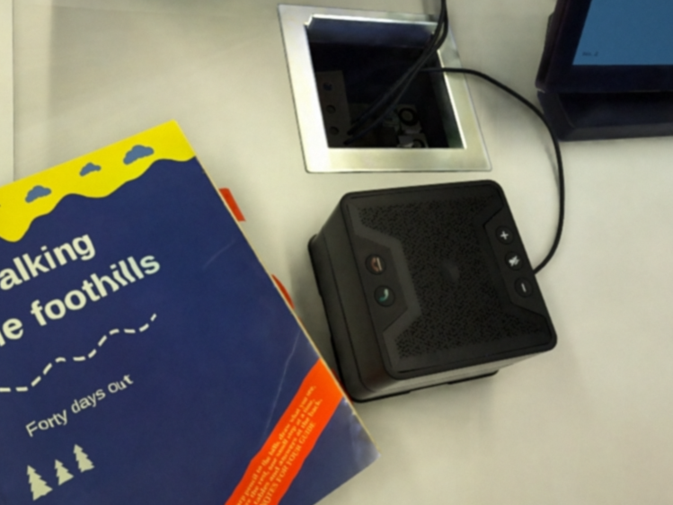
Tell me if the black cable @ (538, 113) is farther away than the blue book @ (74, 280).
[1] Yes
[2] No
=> [1]
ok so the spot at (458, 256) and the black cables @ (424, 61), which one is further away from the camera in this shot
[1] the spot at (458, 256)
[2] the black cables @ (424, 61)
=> [2]
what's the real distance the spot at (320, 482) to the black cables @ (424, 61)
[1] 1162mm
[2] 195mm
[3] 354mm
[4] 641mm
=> [3]
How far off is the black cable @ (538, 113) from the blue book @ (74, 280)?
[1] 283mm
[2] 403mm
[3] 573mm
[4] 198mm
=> [2]
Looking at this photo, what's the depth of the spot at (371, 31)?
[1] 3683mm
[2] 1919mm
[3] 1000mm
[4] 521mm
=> [4]
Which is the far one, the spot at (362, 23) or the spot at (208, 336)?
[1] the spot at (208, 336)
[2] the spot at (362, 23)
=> [2]
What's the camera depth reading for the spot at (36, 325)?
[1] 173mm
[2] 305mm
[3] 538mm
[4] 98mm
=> [2]
